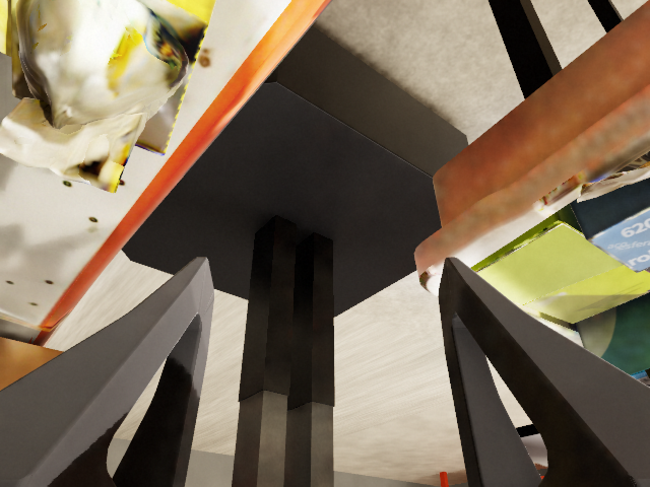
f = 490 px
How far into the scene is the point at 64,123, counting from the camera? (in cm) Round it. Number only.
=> 13
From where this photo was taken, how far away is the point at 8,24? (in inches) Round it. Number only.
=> 5
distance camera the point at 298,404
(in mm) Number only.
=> 841
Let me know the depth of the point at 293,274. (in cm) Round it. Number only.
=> 92
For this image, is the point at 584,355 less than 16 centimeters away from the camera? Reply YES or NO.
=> YES
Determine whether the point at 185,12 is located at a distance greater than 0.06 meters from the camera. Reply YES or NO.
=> YES
